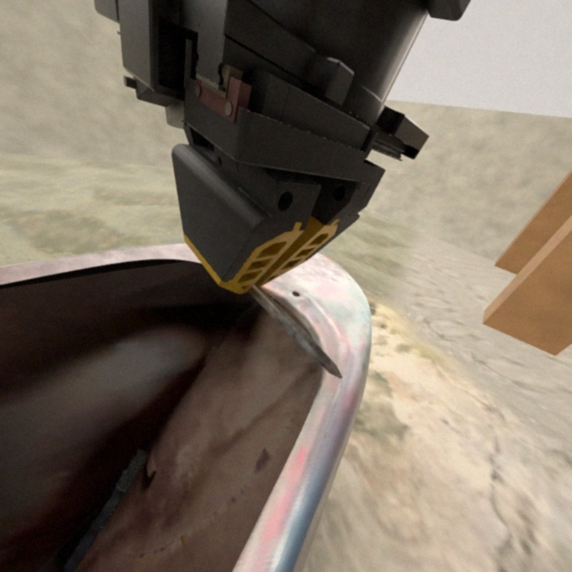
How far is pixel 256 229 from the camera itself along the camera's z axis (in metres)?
0.07

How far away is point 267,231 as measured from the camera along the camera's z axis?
71 mm

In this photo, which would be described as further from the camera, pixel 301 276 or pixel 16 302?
pixel 301 276

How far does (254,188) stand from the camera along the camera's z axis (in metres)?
0.07

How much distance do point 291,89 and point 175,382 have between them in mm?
340

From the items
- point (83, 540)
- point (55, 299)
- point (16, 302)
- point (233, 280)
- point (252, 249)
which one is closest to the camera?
point (252, 249)

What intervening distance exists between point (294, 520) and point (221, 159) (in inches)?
5.51

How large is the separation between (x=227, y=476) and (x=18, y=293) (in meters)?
0.25

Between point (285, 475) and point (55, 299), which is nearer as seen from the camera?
point (285, 475)

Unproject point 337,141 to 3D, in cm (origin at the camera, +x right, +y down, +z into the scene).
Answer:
(1.4, -3.9, 6.1)

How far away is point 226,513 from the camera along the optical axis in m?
0.22

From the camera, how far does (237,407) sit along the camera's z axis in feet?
0.91

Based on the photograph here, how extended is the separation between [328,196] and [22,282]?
236mm

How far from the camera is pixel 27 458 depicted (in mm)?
197

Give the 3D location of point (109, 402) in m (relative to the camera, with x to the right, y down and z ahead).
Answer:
(-0.191, 0.126, 0.240)

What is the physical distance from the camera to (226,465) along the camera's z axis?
246 millimetres

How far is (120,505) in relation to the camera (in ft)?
0.85
